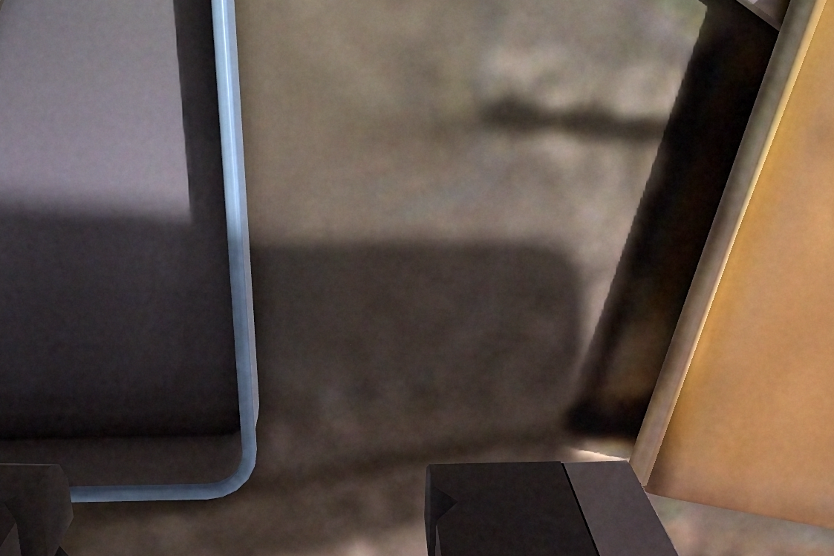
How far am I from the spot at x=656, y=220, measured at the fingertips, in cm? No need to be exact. about 9 centimeters
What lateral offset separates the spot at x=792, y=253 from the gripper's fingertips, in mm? right: 65 millimeters
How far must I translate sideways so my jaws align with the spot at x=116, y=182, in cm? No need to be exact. left: 3 centimeters
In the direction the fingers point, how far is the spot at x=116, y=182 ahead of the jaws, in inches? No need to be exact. about 3 inches
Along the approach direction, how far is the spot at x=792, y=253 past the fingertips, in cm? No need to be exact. about 6 centimeters
